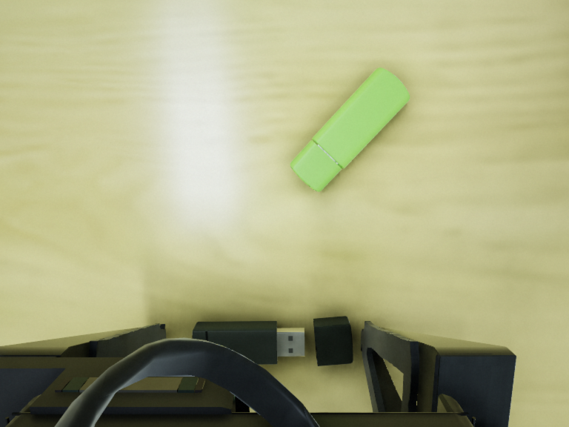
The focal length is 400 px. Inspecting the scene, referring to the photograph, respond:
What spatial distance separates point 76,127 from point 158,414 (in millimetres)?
133

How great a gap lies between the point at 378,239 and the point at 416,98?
6.3 centimetres

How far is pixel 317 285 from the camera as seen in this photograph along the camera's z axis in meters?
0.184

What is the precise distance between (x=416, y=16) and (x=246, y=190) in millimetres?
101

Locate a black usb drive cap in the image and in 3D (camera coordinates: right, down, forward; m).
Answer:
(338,328), at (0.024, 0.051, 0.176)

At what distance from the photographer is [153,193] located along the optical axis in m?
0.177

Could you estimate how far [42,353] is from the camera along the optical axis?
0.106m

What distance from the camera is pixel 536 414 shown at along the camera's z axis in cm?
19.4

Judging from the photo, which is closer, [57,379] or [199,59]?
[57,379]

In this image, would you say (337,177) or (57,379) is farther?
(337,177)

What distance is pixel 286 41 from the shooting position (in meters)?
0.165

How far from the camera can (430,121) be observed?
0.560ft

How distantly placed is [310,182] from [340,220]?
0.024m

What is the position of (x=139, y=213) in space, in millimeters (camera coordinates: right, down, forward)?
(-65, 0, 178)

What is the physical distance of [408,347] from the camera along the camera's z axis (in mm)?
121

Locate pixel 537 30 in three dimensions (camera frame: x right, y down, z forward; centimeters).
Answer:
(10.4, -7.5, 16.4)

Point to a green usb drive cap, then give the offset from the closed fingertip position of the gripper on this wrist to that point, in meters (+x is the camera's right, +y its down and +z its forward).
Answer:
(315, 165), offset (0.022, -0.077, -0.018)

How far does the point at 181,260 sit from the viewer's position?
0.182 m
